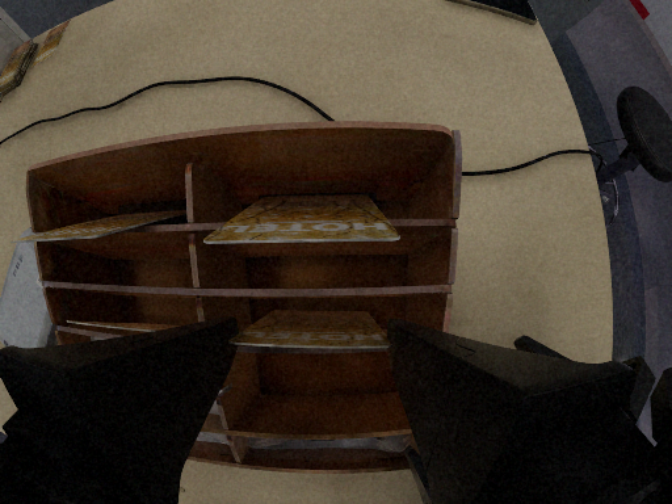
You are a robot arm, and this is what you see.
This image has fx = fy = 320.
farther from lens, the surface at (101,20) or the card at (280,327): The surface at (101,20).
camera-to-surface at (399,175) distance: 0.141 metres.
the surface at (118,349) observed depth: 0.052 metres.
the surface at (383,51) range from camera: 0.262 metres.
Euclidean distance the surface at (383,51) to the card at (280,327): 0.268 metres.
